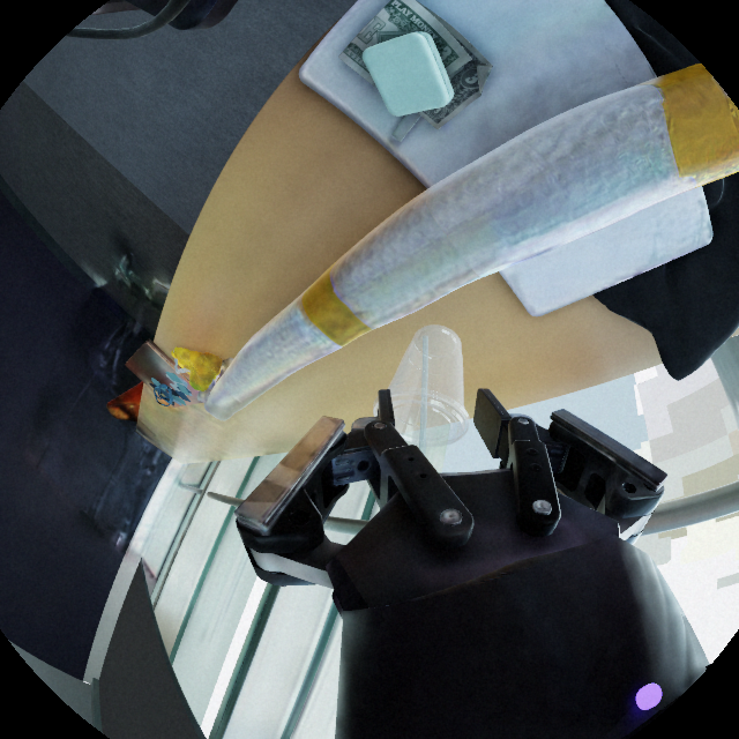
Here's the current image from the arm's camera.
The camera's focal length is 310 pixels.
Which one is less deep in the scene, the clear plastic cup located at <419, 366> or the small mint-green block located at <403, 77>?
Closer: the small mint-green block

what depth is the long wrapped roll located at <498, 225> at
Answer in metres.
It's roughly 0.158 m from the lens.

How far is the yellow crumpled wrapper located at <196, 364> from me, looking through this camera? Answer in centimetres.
54.8 cm from the camera.

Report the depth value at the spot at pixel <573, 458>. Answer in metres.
Approximately 0.109 m.

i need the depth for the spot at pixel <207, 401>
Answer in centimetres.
Around 58.7 cm.

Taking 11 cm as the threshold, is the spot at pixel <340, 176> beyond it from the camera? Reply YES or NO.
YES.

